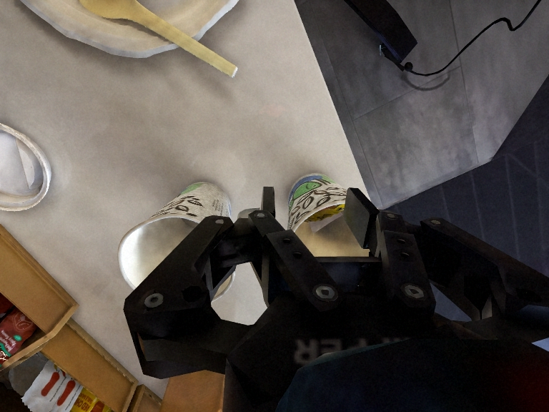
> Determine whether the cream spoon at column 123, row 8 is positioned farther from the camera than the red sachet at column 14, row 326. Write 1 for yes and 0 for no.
0
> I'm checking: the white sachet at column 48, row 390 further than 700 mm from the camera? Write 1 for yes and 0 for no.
0
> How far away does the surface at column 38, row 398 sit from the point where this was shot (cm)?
30.3 cm.
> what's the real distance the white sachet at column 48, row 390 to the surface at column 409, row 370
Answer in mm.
448 mm.
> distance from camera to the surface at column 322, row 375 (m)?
0.041 m.
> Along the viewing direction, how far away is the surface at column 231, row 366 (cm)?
6.3 cm.
